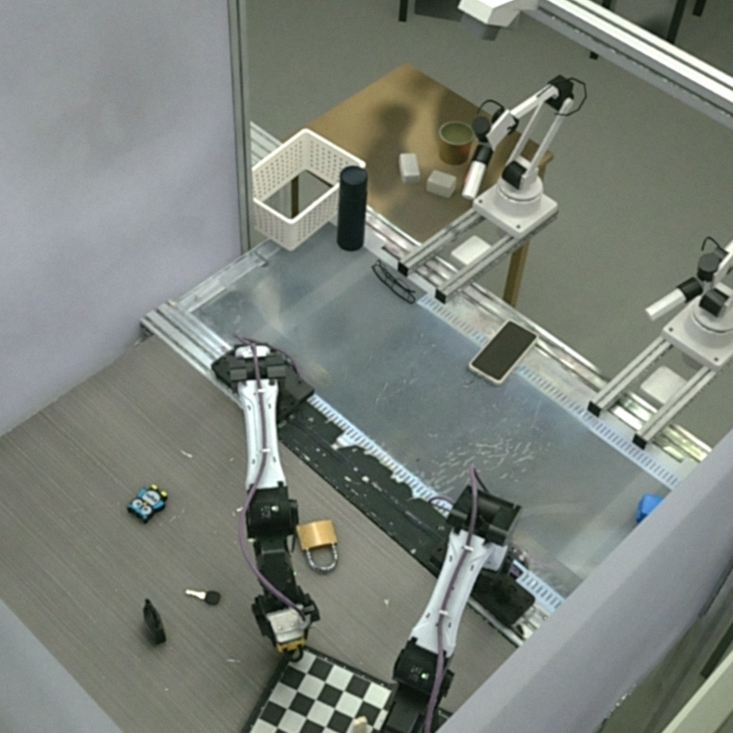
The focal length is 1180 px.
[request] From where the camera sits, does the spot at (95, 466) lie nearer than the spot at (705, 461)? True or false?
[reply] false
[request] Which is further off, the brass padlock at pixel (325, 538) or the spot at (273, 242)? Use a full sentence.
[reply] When the brass padlock at pixel (325, 538) and the spot at (273, 242) are compared by camera distance, the farther is the spot at (273, 242).
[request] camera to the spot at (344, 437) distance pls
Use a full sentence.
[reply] The camera is separated from the spot at (344, 437) by 2.34 m.
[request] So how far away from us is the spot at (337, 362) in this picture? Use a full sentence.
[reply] The z-distance from the camera to the spot at (337, 362) is 2.46 m.
